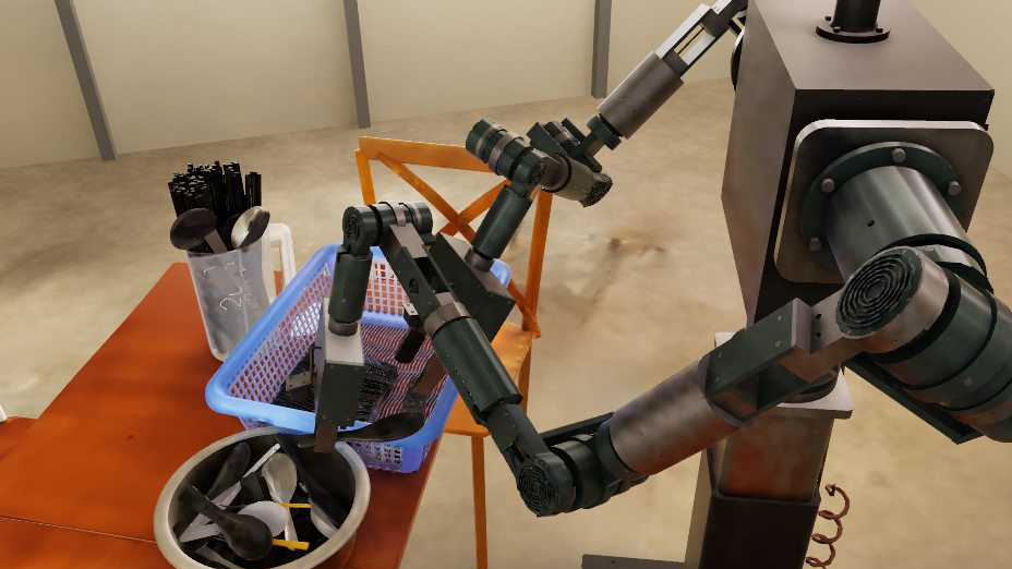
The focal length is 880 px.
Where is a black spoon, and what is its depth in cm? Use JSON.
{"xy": [396, 427], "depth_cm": 109.3}
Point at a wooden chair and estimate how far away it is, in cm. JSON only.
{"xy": [388, 149], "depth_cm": 198.1}
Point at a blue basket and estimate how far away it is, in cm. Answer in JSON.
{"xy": [235, 365], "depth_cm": 128.0}
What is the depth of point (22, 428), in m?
1.874
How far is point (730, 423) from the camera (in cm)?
68.7
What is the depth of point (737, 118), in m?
1.052
